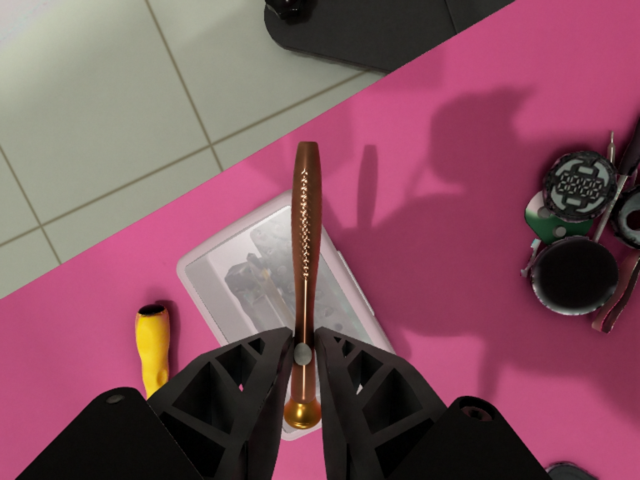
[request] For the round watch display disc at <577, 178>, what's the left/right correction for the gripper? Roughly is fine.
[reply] Right by 5 in.
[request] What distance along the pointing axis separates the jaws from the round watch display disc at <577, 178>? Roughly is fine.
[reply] Approx. 2 in.
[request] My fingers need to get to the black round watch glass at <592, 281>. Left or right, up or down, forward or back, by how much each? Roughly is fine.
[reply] Right by 6 in, up by 0 in, forward by 2 in.
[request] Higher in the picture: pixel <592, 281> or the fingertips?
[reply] Pixel <592, 281>.
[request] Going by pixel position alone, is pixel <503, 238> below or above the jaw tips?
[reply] Above.
